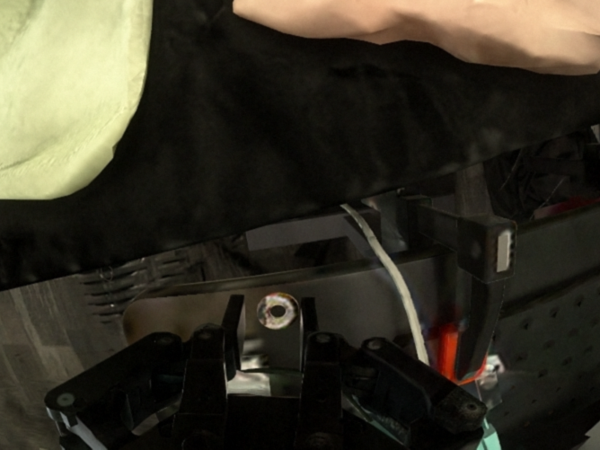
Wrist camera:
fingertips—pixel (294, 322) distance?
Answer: Approx. 1.6 centimeters.
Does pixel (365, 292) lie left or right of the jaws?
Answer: Right.
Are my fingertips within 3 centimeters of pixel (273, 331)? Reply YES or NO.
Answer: YES.
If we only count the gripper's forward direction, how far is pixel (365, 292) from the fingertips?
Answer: Approx. 0.6 centimeters.
